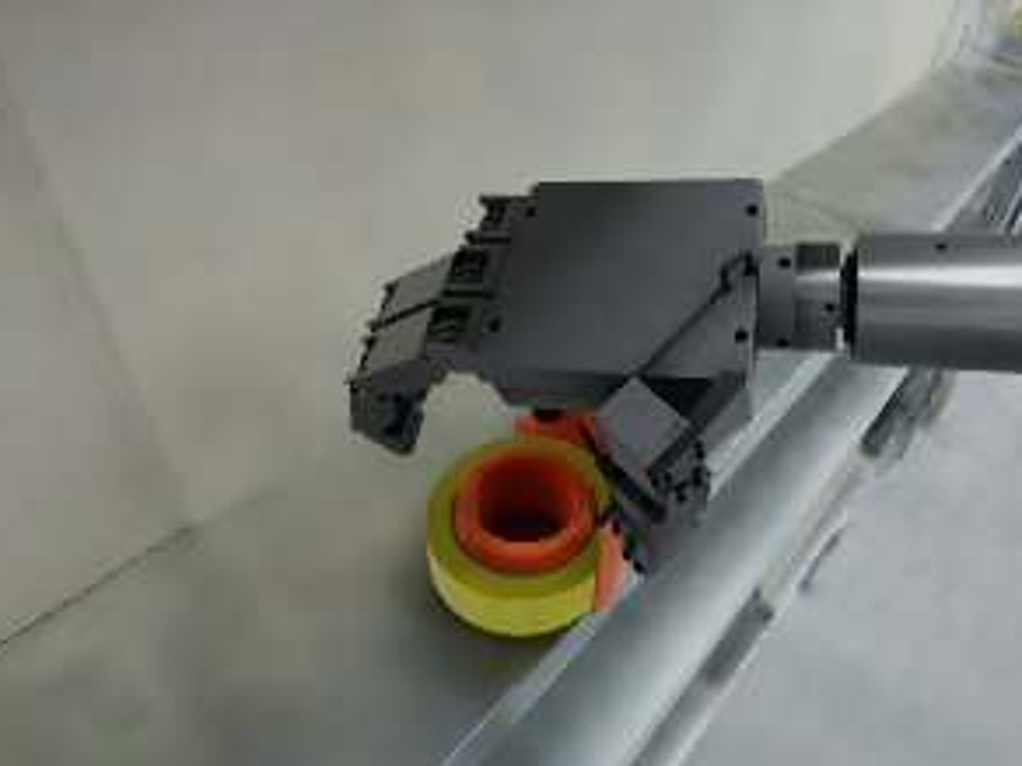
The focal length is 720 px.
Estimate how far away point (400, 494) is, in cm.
43.4
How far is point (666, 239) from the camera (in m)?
0.285
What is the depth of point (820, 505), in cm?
139.0
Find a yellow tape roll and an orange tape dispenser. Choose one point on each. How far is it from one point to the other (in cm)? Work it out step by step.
Yellow tape roll: pixel (523, 603), depth ≈ 34.5 cm
Orange tape dispenser: pixel (561, 491), depth ≈ 40.7 cm
Gap across the image ≈ 4.0 cm
Depth gap = 40.7 - 34.5 = 6.2 cm
Straight-line distance = √(gap across the image² + depth gap²) = √(4.0² + 6.2²) = 7.4 cm
